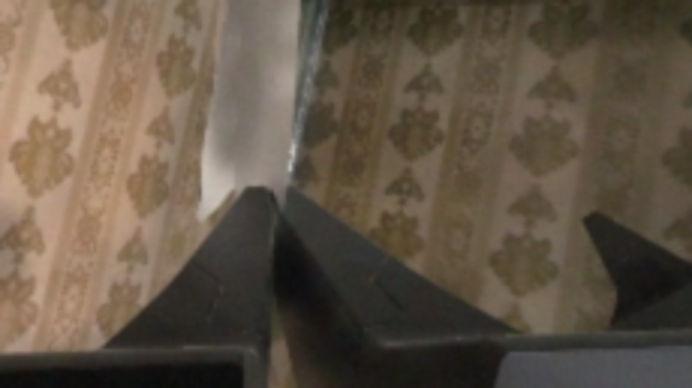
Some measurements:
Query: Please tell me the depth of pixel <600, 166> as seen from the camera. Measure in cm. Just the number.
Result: 66.9
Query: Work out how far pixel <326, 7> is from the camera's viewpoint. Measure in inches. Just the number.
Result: 32.0
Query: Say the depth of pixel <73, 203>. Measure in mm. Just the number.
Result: 489
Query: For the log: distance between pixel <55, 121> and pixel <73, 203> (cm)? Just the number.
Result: 7.9
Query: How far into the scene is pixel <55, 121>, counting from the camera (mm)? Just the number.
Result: 457
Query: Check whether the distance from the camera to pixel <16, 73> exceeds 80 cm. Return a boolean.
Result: False
